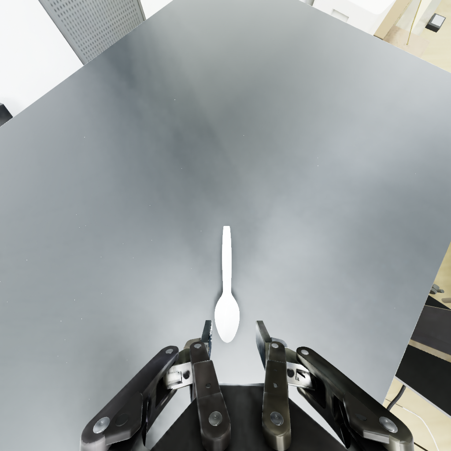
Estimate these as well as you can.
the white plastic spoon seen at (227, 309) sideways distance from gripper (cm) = left: 0.6
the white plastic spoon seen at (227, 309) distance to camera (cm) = 21.2
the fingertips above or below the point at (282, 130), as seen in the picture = below
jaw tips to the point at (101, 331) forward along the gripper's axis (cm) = 4.2
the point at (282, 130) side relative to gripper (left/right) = right
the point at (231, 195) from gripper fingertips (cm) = 17.8
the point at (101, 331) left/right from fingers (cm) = left: 16.8
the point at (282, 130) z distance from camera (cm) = 28.3
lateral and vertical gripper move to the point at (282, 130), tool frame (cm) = right: 9.1 and up: 28.5
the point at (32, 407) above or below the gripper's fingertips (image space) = below
